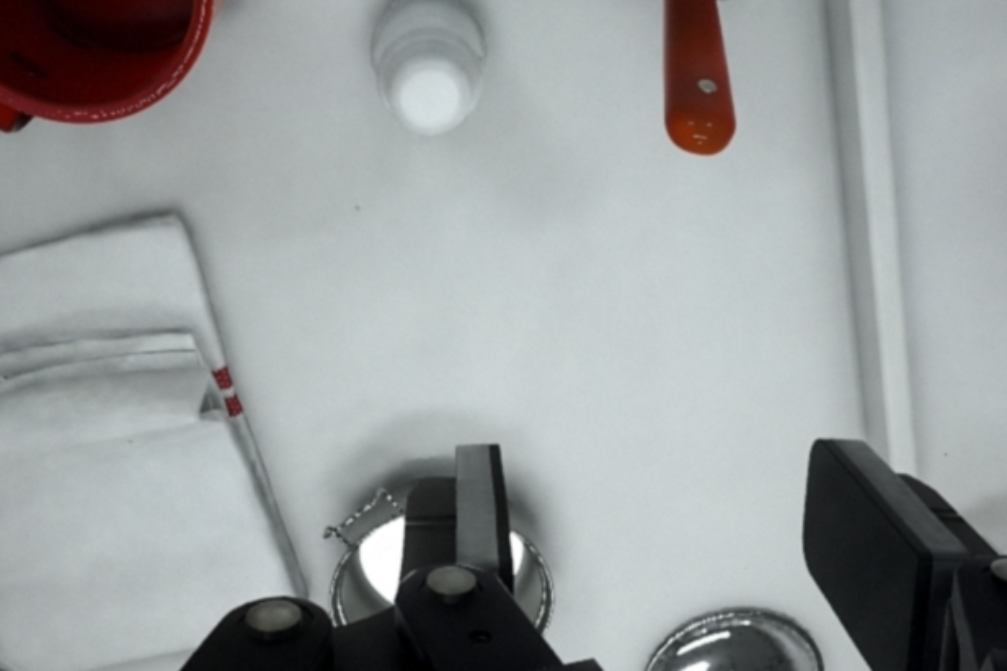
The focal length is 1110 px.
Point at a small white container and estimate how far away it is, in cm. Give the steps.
Position in the image: (415, 33)
Edges: (372, 63), (485, 63)
Size in the image = 485 - 372 = 113 px
Real size ≈ 4.2 cm
Distance = focal length · real size / size in the image = 1110 · 4.2 / 113 = 41.3 cm
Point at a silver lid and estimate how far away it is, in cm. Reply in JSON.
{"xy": [758, 668], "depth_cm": 54.7}
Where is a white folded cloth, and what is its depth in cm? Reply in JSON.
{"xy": [44, 386], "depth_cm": 46.4}
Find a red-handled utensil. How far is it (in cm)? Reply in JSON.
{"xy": [692, 77], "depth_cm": 28.2}
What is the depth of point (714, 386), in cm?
49.7
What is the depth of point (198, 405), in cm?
45.0
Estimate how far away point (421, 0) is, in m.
0.42
